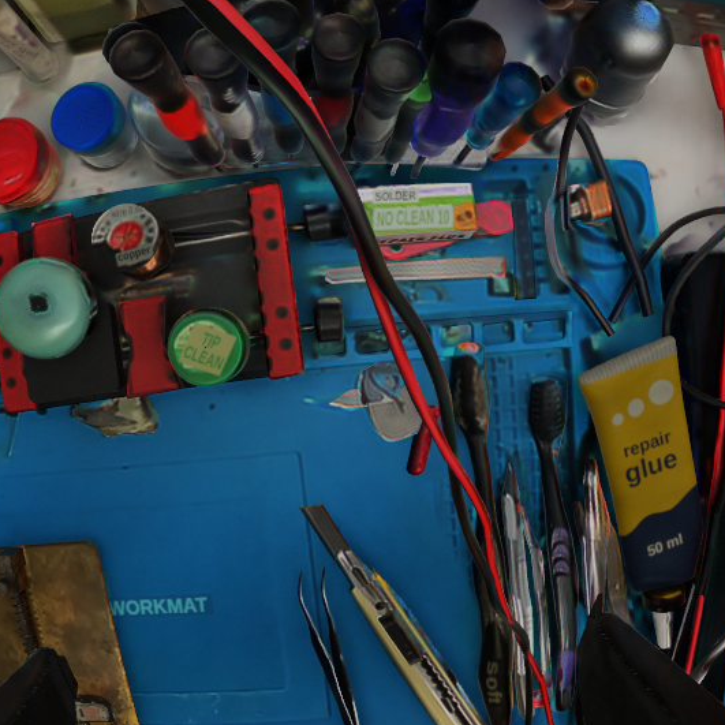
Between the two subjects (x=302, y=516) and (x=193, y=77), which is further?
(x=302, y=516)

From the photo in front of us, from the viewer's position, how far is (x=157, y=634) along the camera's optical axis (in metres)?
0.274

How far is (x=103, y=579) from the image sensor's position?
268mm

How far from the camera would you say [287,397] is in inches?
10.83

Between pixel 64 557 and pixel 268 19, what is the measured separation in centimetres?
23.9

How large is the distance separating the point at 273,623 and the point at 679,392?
204 mm

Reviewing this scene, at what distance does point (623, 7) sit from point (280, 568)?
28.3 centimetres

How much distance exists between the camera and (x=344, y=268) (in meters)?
0.273

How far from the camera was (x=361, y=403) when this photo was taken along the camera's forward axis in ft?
0.902

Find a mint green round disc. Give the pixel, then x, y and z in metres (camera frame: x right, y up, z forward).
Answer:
[48, 328], at (-0.124, 0.015, 0.239)

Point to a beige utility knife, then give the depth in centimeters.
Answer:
(408,649), 26.8 centimeters

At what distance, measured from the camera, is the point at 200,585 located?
0.900 ft

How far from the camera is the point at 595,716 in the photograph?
9.0 cm

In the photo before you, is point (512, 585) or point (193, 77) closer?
point (193, 77)

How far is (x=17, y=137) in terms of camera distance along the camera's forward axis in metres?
0.241

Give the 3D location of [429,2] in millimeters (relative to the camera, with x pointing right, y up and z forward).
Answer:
(21, 107, 173)

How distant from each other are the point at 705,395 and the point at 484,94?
0.555 feet

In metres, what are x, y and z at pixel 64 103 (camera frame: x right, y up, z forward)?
(-0.121, 0.110, 0.238)
